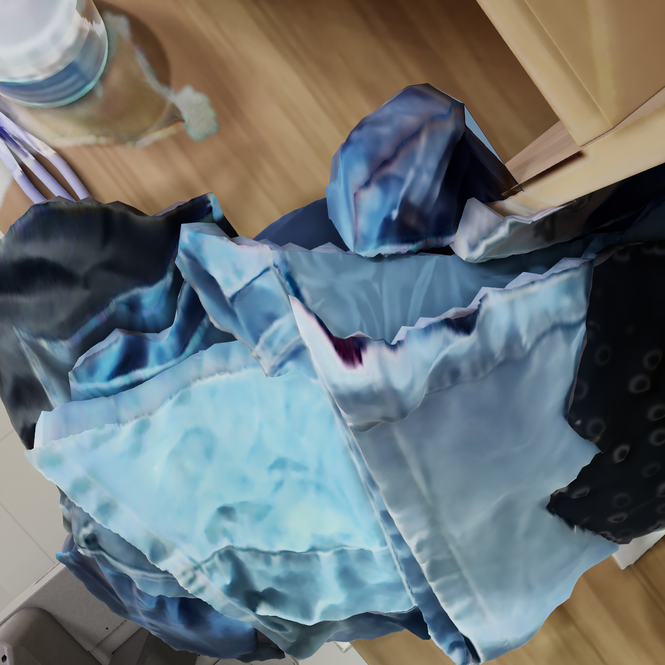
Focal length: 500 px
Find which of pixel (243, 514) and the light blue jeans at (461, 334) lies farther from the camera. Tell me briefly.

Pixel (243, 514) is the farther one.

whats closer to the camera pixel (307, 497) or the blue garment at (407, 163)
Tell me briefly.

The closer one is the blue garment at (407, 163).

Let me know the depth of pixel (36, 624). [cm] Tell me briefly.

92.1 cm from the camera.

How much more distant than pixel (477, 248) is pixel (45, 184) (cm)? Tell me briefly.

About 16.0 cm.

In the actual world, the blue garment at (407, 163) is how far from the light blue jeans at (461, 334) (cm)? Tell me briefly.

Estimated: 7.3 cm.

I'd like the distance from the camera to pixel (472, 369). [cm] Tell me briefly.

Looks like 18.4 cm.

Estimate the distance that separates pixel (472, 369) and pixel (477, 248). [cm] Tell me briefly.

My estimate is 4.7 cm.

